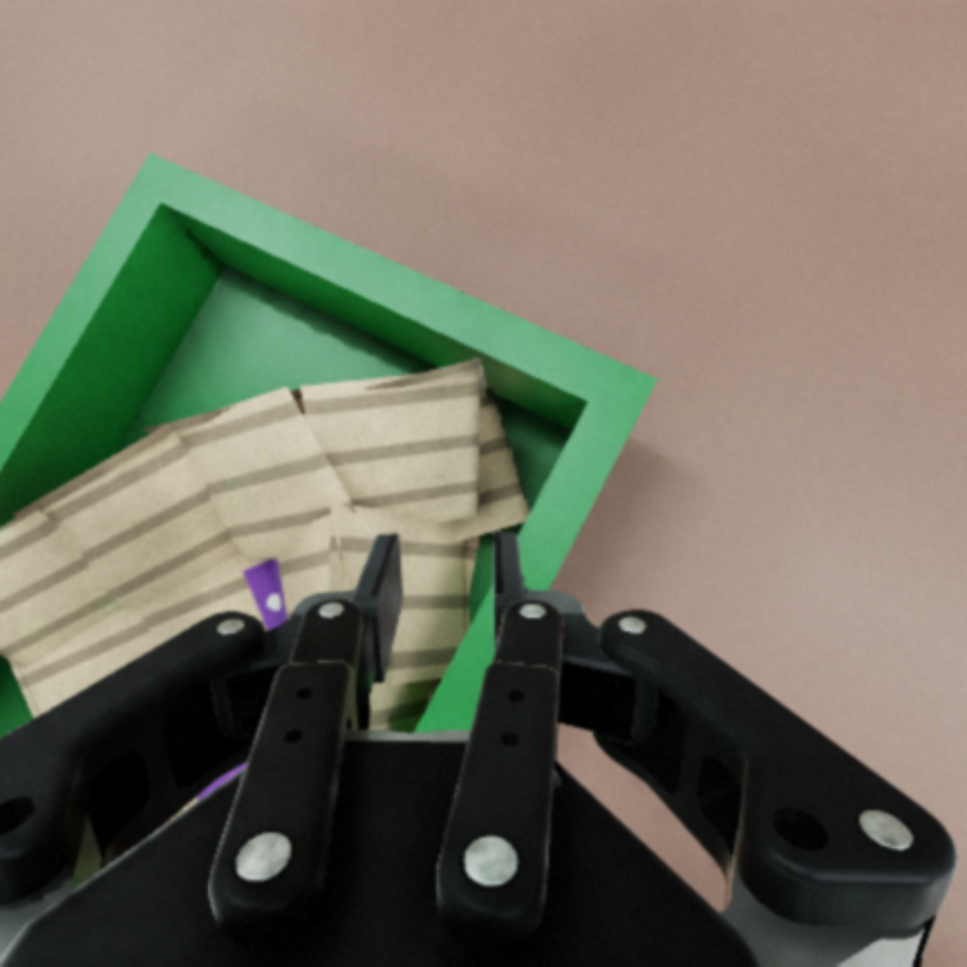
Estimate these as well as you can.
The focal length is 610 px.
pixel 34,439 forward separation from fingertips along the tool axis ... 14.5 centimeters.
pixel 334,267 or pixel 448,468 closer to end-of-arm tool ... Pixel 448,468.
L/R offset from the jaws to pixel 34,439 ... Left by 22.3 centimeters.
